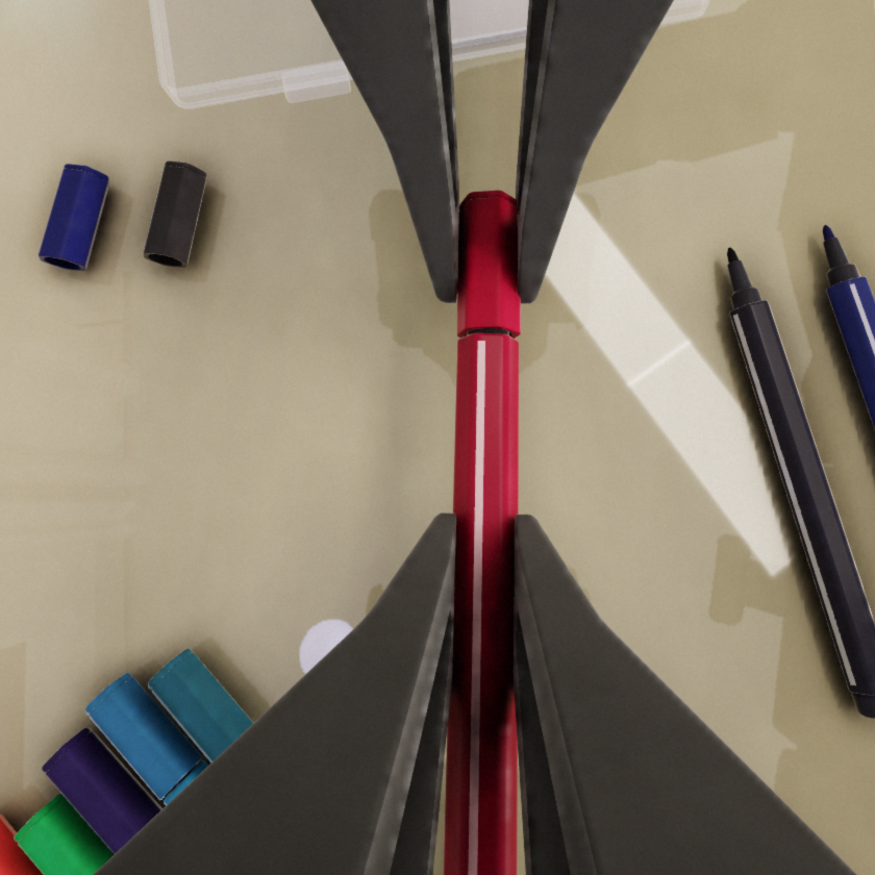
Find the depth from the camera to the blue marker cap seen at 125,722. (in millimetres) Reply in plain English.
The blue marker cap seen at 125,722 sits about 138 mm away.
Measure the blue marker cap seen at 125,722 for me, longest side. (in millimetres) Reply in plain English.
I'd say 26 mm.
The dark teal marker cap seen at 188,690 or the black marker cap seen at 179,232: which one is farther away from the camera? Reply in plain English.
I'd go with the black marker cap.
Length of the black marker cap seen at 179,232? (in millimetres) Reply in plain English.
28 mm, roughly.
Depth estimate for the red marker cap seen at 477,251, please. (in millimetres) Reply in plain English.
Roughly 112 mm.
